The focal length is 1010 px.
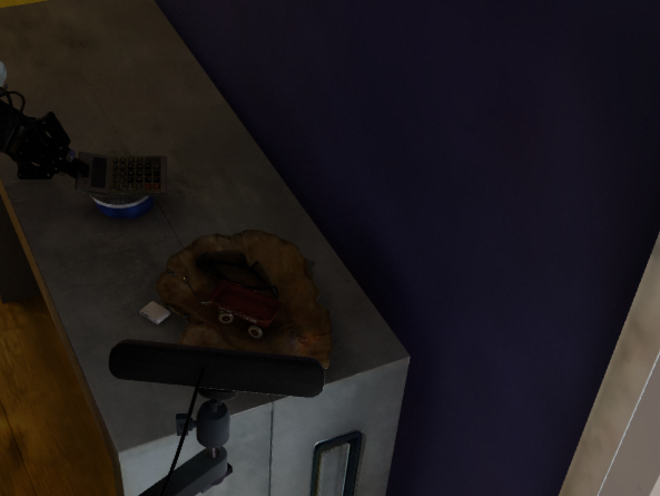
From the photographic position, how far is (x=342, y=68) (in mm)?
1511

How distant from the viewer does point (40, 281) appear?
5.227 feet

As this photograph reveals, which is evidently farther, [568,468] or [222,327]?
[222,327]

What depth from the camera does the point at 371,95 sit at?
57.16 inches

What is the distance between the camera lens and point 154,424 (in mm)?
1343

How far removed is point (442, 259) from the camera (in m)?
1.392

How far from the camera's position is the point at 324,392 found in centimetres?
143.1

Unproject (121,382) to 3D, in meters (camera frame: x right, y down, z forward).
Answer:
(-0.290, 0.188, 1.394)

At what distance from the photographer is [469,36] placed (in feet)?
3.926

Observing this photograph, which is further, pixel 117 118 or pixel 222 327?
pixel 117 118

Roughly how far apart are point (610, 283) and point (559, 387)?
0.628ft

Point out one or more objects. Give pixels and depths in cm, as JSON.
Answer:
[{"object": "gray calculator", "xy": [112, 177], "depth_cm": 164.8}]

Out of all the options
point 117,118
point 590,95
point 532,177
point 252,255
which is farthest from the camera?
point 117,118

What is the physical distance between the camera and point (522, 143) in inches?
45.52

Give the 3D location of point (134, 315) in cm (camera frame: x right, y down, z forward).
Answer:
(-29.1, 10.1, 149.4)

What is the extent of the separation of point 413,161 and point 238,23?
58.7cm

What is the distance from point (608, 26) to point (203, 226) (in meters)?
0.844

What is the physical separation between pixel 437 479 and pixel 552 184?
2.126 ft
